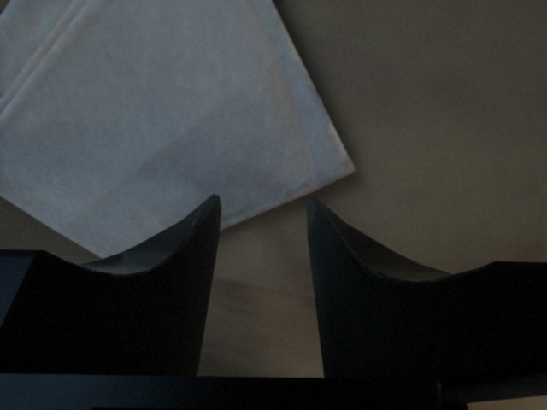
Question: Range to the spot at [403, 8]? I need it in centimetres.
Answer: 11.9 cm.

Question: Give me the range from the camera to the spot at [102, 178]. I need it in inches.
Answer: 6.2 in.

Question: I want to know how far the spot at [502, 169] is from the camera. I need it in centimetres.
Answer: 16.7 cm.

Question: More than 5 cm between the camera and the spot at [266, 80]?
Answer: Yes.

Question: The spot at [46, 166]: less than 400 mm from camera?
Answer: Yes.

